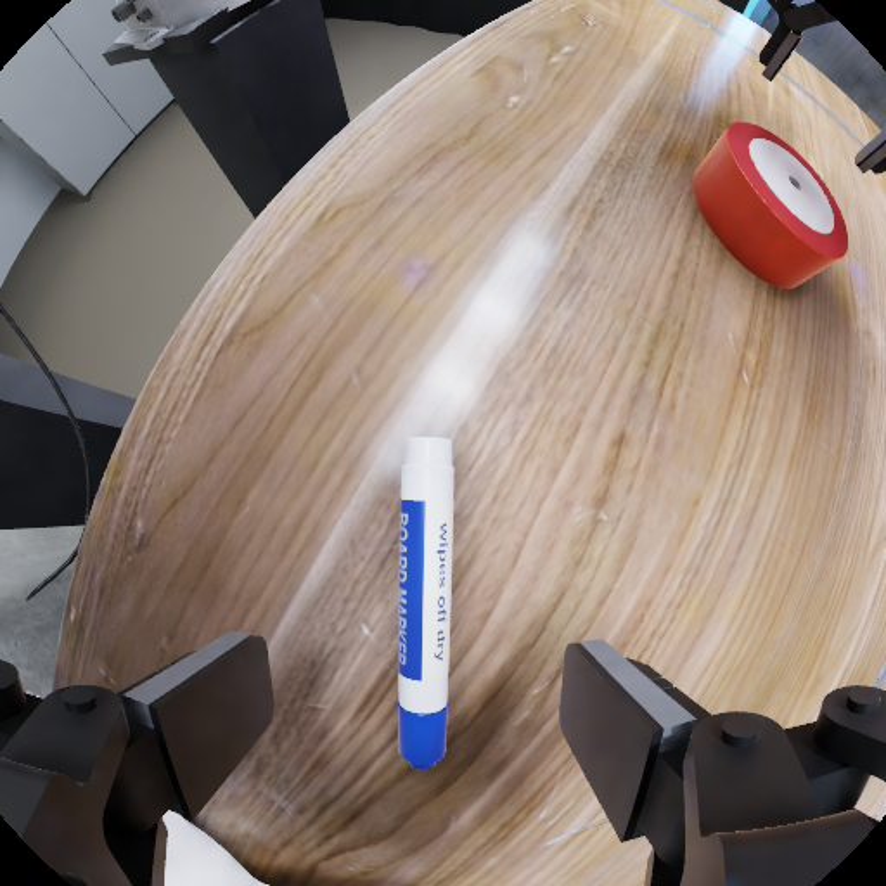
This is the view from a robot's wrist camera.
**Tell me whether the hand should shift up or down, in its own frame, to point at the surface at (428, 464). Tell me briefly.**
It's up in the gripper's frame.

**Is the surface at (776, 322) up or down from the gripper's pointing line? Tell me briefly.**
Shift up.

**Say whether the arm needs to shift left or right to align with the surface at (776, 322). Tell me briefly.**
I'm going with right.

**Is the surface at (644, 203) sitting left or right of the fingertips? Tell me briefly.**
Hmm, right.

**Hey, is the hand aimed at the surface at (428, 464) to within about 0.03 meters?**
No.

